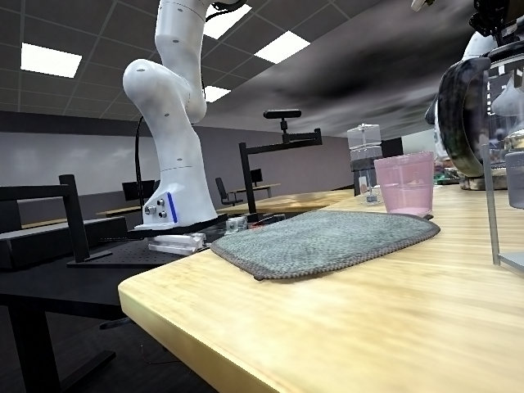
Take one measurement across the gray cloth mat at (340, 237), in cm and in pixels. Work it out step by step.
Physical size ≈ 23.1 cm
Opposite edges: (224, 258), (431, 221)
Size in the image = √((431 - 224)² + (258 - 221)²) = 210 px
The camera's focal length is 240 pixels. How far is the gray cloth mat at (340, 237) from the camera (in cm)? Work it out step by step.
Depth = focal length · physical size / size in the image = 240 · 23.1 / 210 = 26.4 cm
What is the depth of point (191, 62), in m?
0.606
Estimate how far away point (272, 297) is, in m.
0.156
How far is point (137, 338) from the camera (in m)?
1.448
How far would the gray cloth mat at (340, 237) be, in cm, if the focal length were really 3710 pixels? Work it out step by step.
Depth = focal length · physical size / size in the image = 3710 · 23.1 / 210 = 408.1 cm
